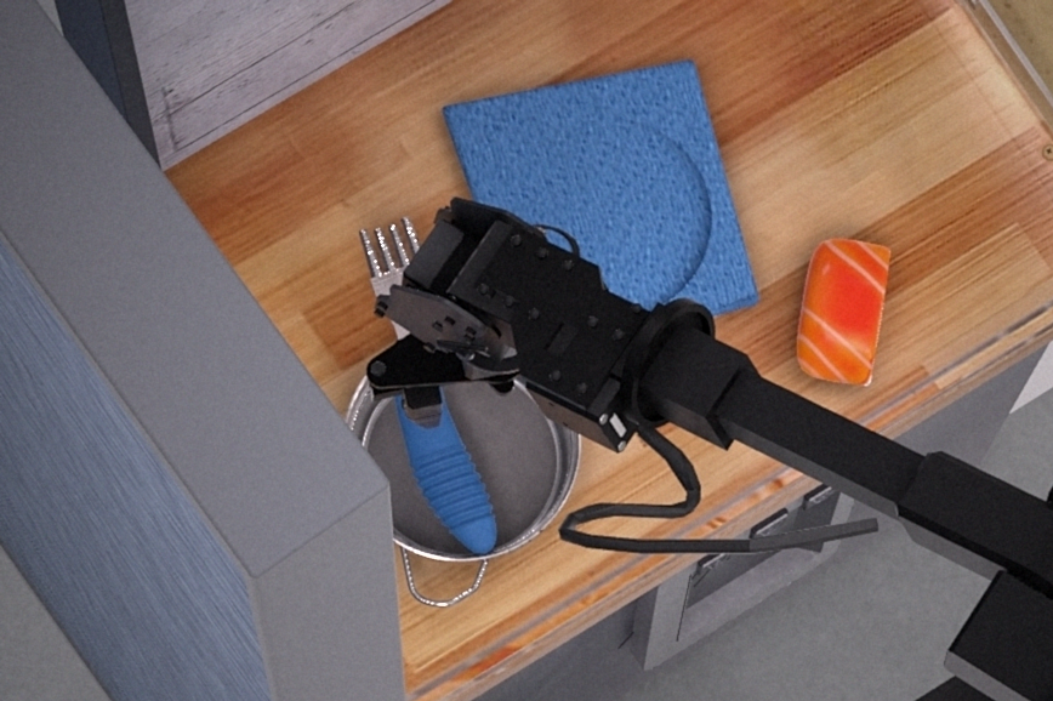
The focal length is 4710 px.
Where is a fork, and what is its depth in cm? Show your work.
Position in the image: (451, 496)
Edge pixels: (416, 485), (469, 462)
Apparent size = √((469 − 416)² + (485 − 462)²) = 58 px
True size ≈ 2.4 cm
Distance from the camera = focal length × true size ÷ apparent size = 4710 × 2.4 ÷ 58 = 194.9 cm
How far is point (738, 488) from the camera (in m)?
1.998
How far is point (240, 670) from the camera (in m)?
1.598
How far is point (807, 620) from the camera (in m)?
2.547
